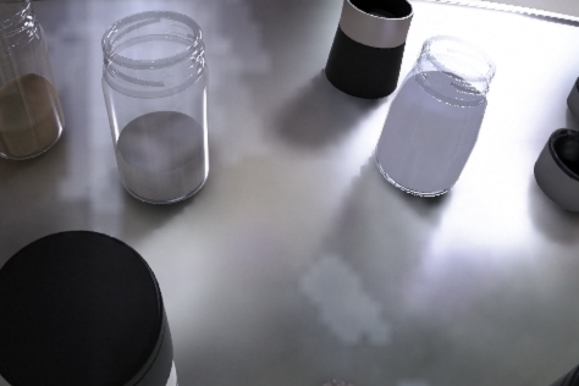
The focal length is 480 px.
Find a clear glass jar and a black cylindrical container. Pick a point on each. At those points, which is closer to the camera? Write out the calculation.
Clear glass jar: pixel (143, 77), depth ≈ 19.1 cm
Black cylindrical container: pixel (378, 31), depth ≈ 30.0 cm
Compare the depths: 19.1 < 30.0
Answer: clear glass jar
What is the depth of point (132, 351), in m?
0.085
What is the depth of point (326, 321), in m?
0.218
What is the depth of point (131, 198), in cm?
25.1
